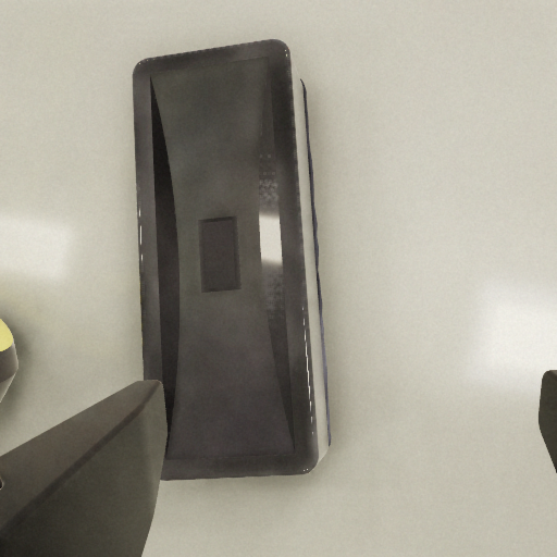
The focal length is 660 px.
1. The black duster at (212, 165) is how far from the camera in cm?
19.0
2. Need depth of point (287, 332) from the camera. [cm]
18.0
3. Farther one, point (182, 159) or point (29, 471)?
point (182, 159)
4. Point (226, 213) from the black duster at (212, 165), distance in cm?
1.5
